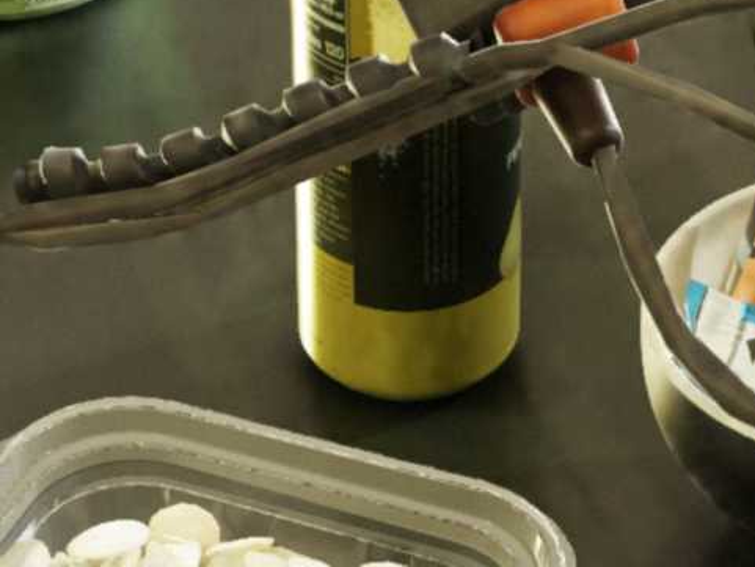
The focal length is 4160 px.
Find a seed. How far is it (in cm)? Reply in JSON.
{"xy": [121, 541], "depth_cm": 93.7}
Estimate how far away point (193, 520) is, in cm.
94.9
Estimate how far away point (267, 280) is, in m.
1.10
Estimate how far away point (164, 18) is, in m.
1.20
